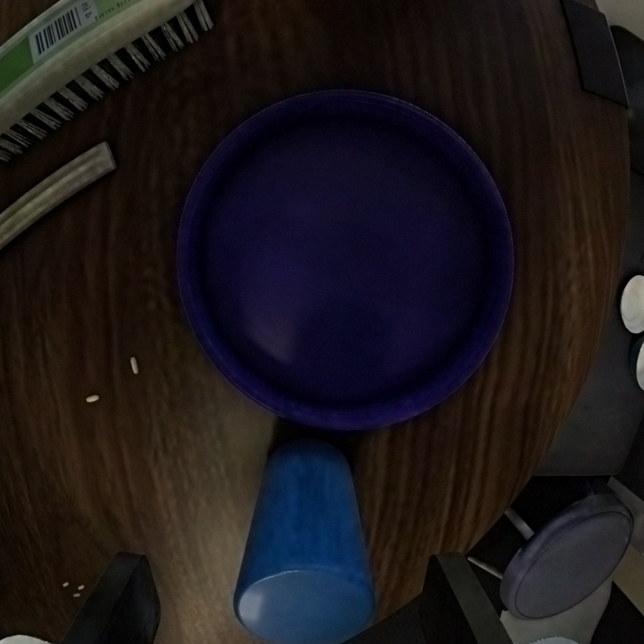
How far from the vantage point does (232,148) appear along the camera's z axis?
9.7 cm

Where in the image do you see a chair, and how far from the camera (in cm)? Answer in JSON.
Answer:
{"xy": [589, 543], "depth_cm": 85.9}

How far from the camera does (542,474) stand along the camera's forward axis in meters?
0.903

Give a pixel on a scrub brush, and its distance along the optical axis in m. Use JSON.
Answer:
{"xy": [115, 7], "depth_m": 0.072}

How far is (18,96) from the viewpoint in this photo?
0.244 ft

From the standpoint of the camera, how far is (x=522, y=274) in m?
0.116

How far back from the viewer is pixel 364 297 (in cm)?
11.3

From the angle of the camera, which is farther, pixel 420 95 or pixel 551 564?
pixel 551 564

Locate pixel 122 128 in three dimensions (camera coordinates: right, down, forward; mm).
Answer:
(-66, -65, 106)

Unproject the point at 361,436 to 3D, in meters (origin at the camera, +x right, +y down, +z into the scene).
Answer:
(0.013, 0.037, 0.121)

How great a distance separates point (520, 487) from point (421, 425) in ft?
0.177

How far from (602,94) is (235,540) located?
0.225 metres

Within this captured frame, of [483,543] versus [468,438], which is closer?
[468,438]

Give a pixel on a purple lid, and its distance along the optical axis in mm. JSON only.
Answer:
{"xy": [403, 298], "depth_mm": 113}

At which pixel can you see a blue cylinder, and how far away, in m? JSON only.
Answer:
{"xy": [310, 592], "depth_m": 0.062}

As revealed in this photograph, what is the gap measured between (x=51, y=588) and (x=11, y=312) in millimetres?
145

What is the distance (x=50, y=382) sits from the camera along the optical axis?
0.116 meters

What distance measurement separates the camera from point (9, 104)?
0.075 meters

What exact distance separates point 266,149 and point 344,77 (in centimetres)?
3.6

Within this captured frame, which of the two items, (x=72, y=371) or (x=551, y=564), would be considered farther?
(x=551, y=564)

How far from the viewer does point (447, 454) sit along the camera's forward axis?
0.123 metres
